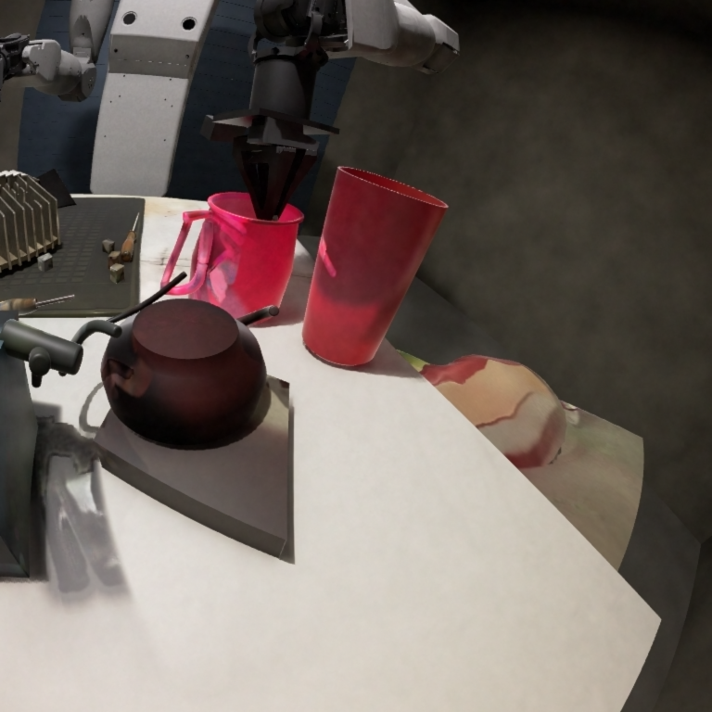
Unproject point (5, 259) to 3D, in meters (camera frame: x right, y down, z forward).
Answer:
(-0.383, -0.106, 0.259)

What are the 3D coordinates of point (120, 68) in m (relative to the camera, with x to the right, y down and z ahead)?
(-0.466, -0.569, 0.456)

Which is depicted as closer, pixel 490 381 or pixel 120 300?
pixel 120 300

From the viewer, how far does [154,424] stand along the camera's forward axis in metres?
0.168

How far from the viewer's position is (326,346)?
0.322m

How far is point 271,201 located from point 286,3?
18.8 cm

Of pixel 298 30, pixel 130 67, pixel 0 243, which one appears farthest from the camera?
pixel 130 67

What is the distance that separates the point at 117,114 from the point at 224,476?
778mm

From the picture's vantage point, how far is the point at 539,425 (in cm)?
49.8

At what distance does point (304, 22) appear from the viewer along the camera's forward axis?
8.60 inches

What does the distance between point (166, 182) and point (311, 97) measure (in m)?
0.567

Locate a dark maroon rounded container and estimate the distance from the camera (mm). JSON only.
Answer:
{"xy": [167, 445], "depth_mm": 179}

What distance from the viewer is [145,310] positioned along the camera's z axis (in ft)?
0.640

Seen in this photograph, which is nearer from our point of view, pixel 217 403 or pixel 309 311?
pixel 217 403

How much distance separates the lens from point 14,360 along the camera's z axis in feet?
0.449

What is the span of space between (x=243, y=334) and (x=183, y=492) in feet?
0.348

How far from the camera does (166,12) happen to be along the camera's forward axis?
1.288ft

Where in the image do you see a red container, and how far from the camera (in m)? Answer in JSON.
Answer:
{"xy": [369, 222], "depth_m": 0.253}

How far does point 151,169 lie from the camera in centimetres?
63.1
